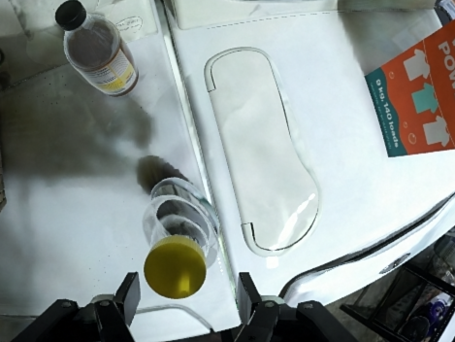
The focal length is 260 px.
[INFO] tool tip to the amber vinegar bottle seen at x=110, y=76 along axis: 14.6 cm
[INFO] the point at x=279, y=245 left-right relation to gripper: Right
[INFO] the white detergent compartment lid seen at x=254, y=108 forward separation from fingertips along the tool axis: 21.6 cm
[INFO] end effector centering move for the white detergent compartment lid seen at x=254, y=108: Right by 9.2 cm; up by 13.8 cm
[INFO] the amber vinegar bottle seen at x=110, y=76 L-R distance from jaws: Left by 9.8 cm
